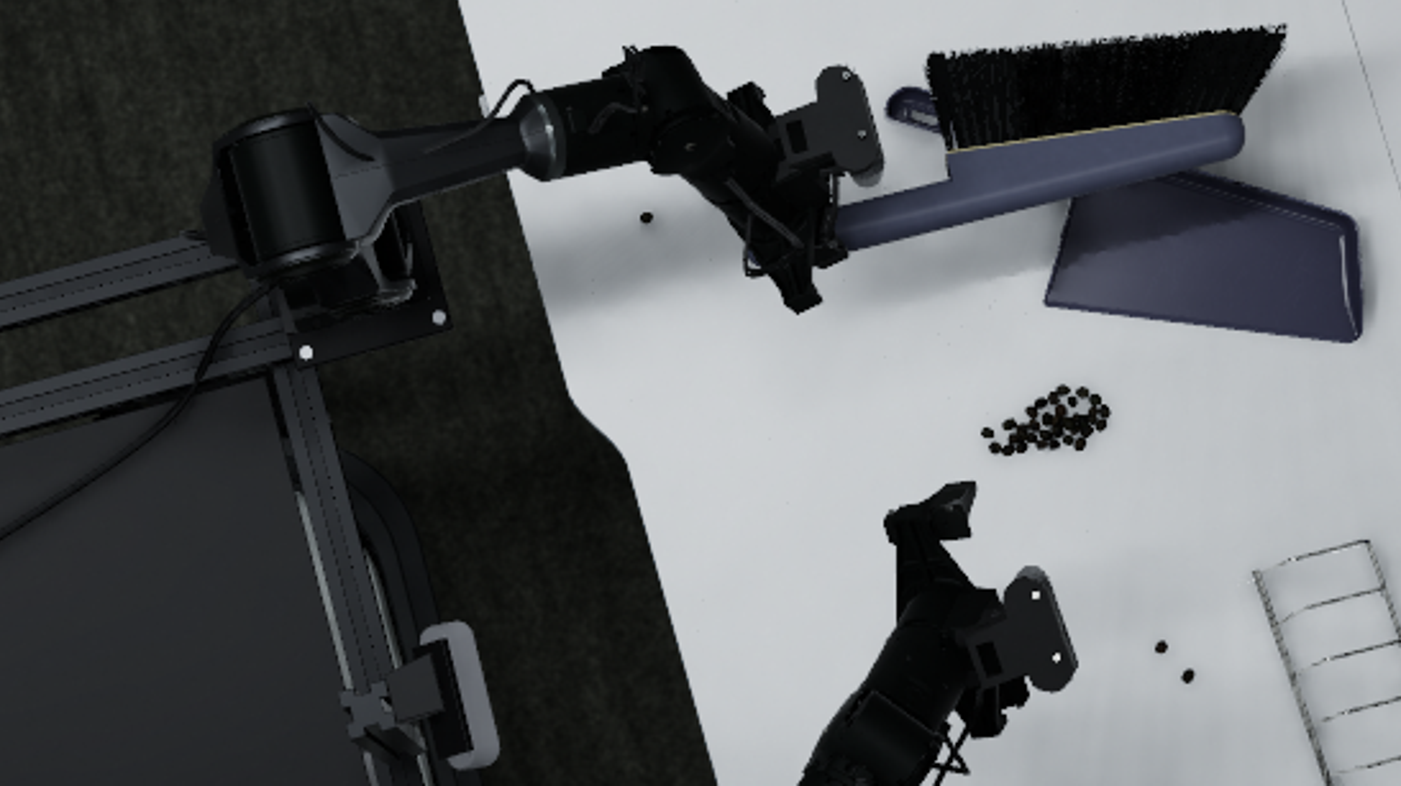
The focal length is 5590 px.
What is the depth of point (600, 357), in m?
3.891
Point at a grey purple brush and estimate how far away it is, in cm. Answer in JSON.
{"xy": [1079, 111], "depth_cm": 374.1}
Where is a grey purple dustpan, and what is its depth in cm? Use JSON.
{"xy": [1179, 241], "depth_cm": 390.6}
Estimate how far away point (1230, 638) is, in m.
3.866
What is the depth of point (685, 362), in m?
3.891
